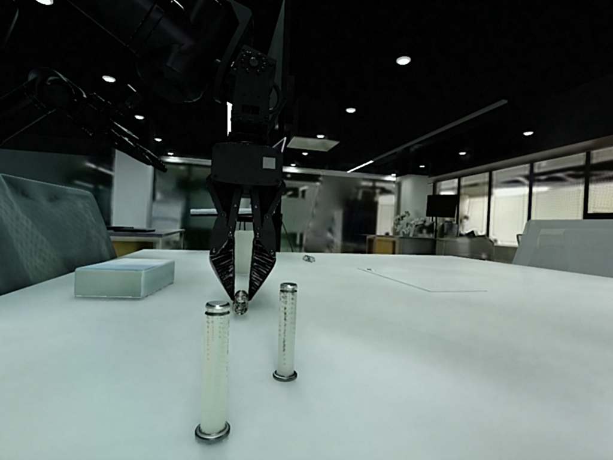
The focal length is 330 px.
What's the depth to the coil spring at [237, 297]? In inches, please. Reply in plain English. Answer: That's 13.4 in.
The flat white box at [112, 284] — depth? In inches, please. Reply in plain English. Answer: Maybe 15.4 in.
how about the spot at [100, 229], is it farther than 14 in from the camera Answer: Yep.
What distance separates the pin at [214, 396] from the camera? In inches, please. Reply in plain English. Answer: It's roughly 5.5 in from the lens.
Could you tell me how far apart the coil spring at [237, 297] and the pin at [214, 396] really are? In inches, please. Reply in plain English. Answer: Approximately 8.0 in.
